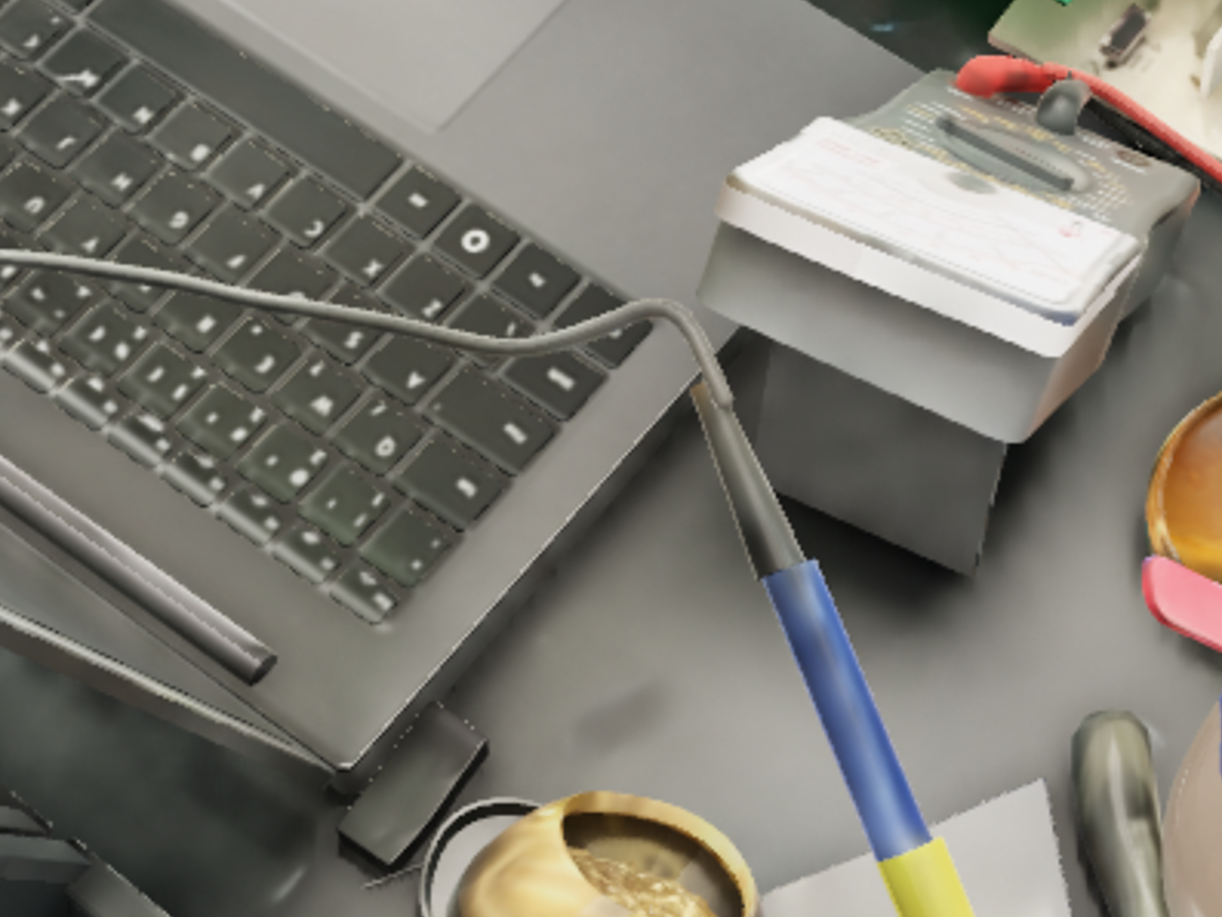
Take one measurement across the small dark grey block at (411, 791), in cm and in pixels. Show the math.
Actual size ~ 3.9 cm
Endpoints: (363, 858), (464, 720)
Size in pixels = sqrt((464 - 363)**2 + (858 - 720)**2) = 171 px
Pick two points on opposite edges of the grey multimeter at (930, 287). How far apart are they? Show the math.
Actual size ~ 8.8 cm
Endpoints: (742, 166), (1081, 384)
Size in pixels = sqrt((1081 - 742)**2 + (384 - 166)**2) = 403 px
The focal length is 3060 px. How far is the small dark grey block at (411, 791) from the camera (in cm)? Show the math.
Distance from the camera = focal length * actual size / size in pixels = 3060 * 3.9 / 171 = 69.8 cm
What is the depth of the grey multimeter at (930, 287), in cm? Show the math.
Distance from the camera = focal length * actual size / size in pixels = 3060 * 8.8 / 403 = 66.8 cm
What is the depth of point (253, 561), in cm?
71.4
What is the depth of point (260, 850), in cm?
69.7
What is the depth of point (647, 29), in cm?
78.9
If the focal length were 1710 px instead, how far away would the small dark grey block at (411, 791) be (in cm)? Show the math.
Distance from the camera = focal length * actual size / size in pixels = 1710 * 3.9 / 171 = 39.0 cm
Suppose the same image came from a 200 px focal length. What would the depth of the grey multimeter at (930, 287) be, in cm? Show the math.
Distance from the camera = focal length * actual size / size in pixels = 200 * 8.8 / 403 = 4.4 cm
